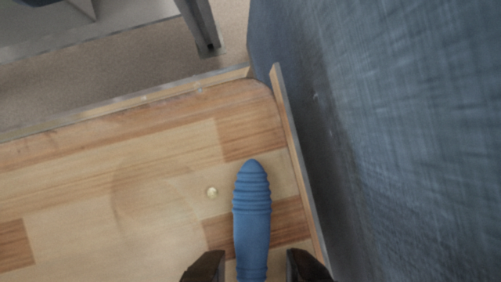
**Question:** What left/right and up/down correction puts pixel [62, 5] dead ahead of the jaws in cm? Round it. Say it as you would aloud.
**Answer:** Twenty-six centimetres left; twenty-five centimetres up

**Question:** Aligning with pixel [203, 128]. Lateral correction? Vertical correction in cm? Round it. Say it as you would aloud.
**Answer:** Three centimetres left; eight centimetres up

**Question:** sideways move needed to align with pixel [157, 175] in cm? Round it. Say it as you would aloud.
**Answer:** Six centimetres left

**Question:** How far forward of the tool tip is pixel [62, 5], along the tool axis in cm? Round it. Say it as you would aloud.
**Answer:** Twenty-five centimetres

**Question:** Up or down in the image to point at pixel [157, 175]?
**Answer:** Up

